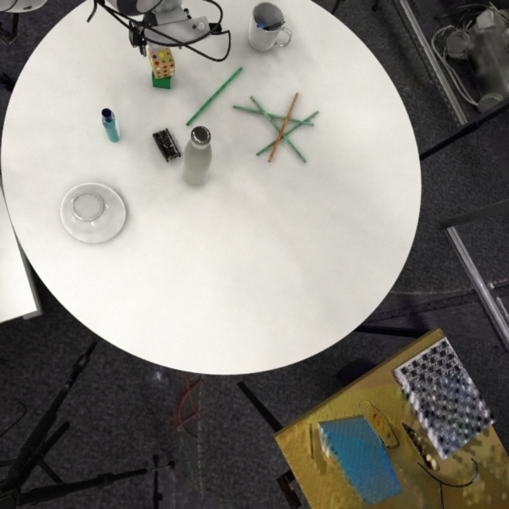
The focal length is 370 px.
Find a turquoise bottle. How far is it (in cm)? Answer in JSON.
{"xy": [114, 131], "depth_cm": 94.4}
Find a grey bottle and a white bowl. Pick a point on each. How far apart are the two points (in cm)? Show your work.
Grey bottle: pixel (193, 177), depth ≈ 95.5 cm
White bowl: pixel (106, 211), depth ≈ 90.1 cm
Offset across the image ≈ 22.1 cm
Depth offset = 95.5 - 90.1 = 5.4 cm
Straight-line distance = sqrt(offset across the image^2 + depth offset^2) = sqrt(22.1^2 + 5.4^2) = 22.8 cm
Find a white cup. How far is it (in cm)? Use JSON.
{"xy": [264, 42], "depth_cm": 107.5}
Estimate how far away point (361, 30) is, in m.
2.104
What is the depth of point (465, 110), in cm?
218.3
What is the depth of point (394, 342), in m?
1.890
